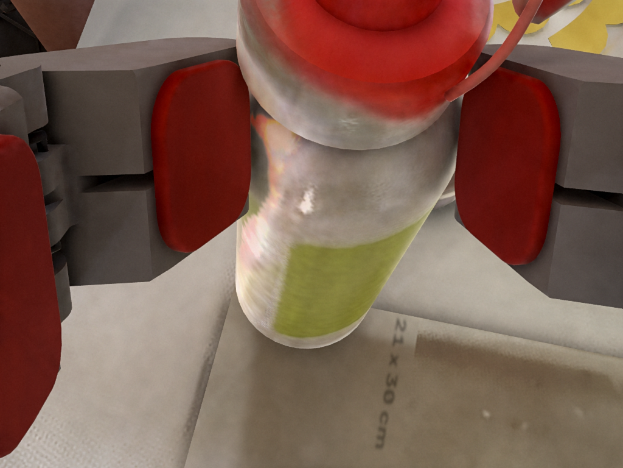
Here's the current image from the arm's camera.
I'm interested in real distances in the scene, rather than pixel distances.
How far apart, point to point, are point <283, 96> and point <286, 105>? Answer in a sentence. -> It comes to 0.002 m.
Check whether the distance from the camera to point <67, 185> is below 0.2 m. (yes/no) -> Yes.
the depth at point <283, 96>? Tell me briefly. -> Depth: 0.113 m.
